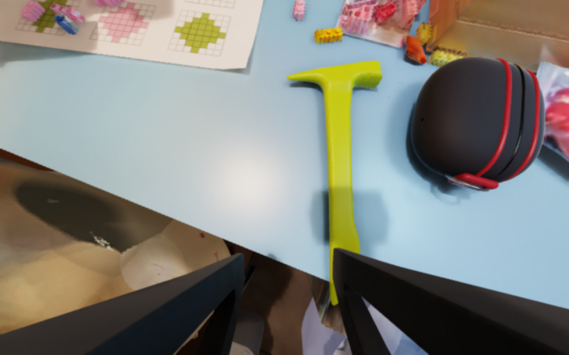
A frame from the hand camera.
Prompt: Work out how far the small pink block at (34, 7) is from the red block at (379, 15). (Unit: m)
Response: about 0.295 meters

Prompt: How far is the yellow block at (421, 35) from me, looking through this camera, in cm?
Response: about 14.4 centimeters

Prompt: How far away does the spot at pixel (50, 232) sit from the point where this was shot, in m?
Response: about 0.120 meters

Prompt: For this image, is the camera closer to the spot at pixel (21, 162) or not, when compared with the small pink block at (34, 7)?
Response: no

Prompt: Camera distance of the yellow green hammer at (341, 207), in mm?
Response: about 115 millimeters

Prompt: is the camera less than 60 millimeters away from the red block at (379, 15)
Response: no

